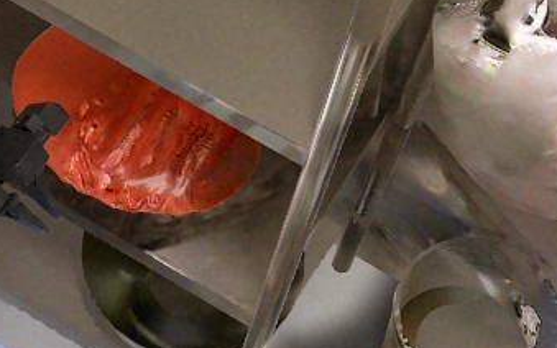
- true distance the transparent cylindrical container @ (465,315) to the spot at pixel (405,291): 0.12 meters
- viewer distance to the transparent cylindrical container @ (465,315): 2.49 meters
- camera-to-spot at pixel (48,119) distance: 1.77 meters
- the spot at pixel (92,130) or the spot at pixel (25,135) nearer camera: the spot at pixel (25,135)
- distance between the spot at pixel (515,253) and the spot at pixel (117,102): 0.64 meters
